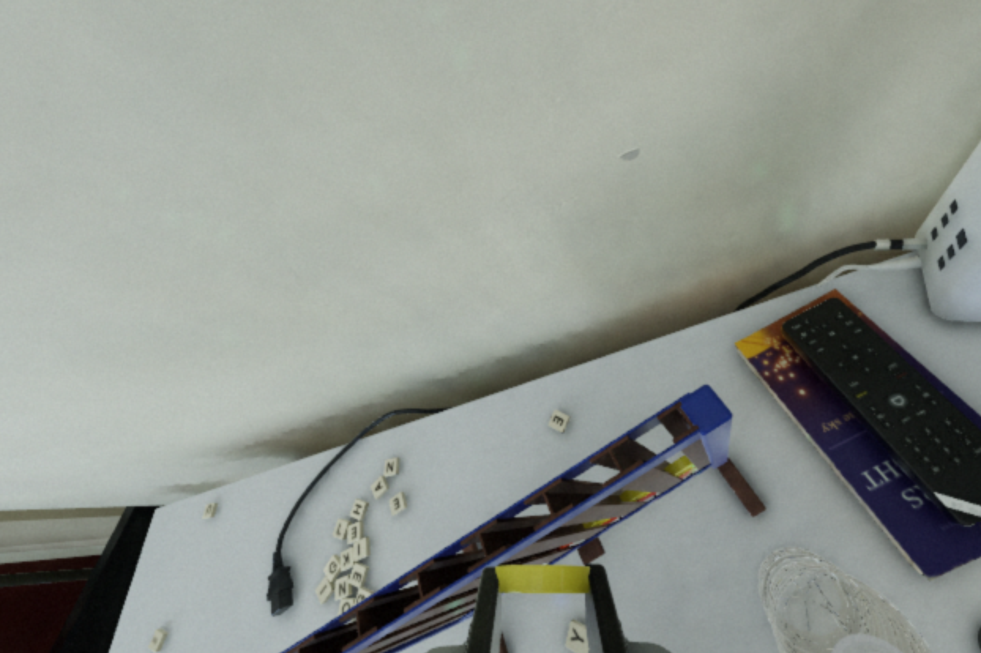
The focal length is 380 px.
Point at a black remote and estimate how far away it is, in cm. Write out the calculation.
Position in the image: (961, 488)
Edge pixels: (879, 444), (933, 386)
Apparent size = sqrt((933 - 879)^2 + (444 - 386)^2) = 79 px
True size ≈ 5.6 cm
Depth = focal length * true size / apparent size = 380 * 5.6 / 79 = 26.9 cm
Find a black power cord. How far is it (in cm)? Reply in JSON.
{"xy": [276, 597], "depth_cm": 44.3}
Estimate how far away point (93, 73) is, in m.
0.174
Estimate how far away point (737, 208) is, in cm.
33.6
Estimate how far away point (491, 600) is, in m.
0.110
